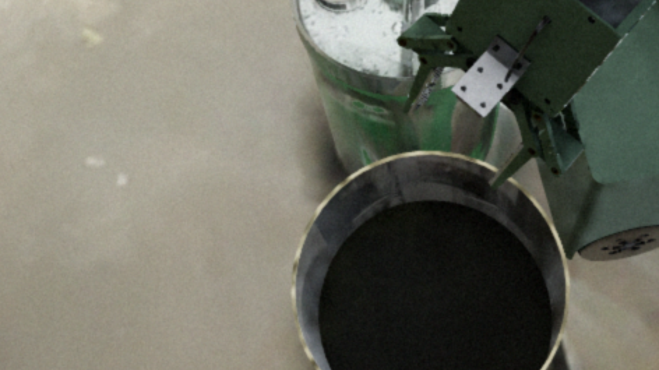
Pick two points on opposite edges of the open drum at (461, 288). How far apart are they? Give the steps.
Physical size: about 31.0 cm
Opposite edges: (292, 288), (569, 288)
Size in pixels = 569 - 292 = 277 px
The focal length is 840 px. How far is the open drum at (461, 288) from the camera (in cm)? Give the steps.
Distance = focal length * physical size / size in pixels = 840 * 31.0 / 277 = 94.0 cm
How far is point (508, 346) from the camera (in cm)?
101.2
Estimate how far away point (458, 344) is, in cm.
102.0
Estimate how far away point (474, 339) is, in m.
1.020
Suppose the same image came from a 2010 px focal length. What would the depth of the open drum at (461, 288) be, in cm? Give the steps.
Distance = focal length * physical size / size in pixels = 2010 * 31.0 / 277 = 224.9 cm
